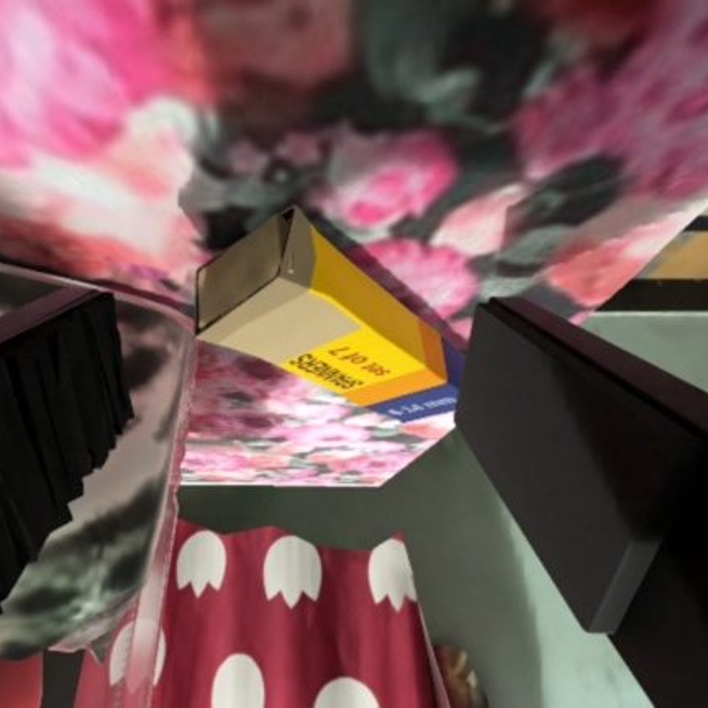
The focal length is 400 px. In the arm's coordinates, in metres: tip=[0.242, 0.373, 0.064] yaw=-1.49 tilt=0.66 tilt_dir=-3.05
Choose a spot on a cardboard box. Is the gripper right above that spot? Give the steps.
Cardboard box: pixel (307, 317)
Where the gripper would land: (296, 284)
Error right in the image ~ 0.003 m
Error up in the image ~ -0.014 m
Image right, in the arm's axes = (cos(yaw), sin(yaw)) = (cos(-1.49), sin(-1.49)) = (0.081, -0.997)
Image up, in the arm's axes = (-sin(yaw), cos(yaw)) = (0.997, 0.081)
Move = error right * image right + error up * image up = 0.003 * (0.081, -0.997) + (-0.014) * (0.997, 0.081) = (-0.014, -0.004) m
Target = tip + move = (0.242, 0.373) + (-0.014, -0.004) = (0.228, 0.369) m
Length of the move = sqrt((-0.014)**2 + (-0.004)**2) = 0.015 m
Lined up (within 0.02 m)? 0.015 < 0.02, so yes
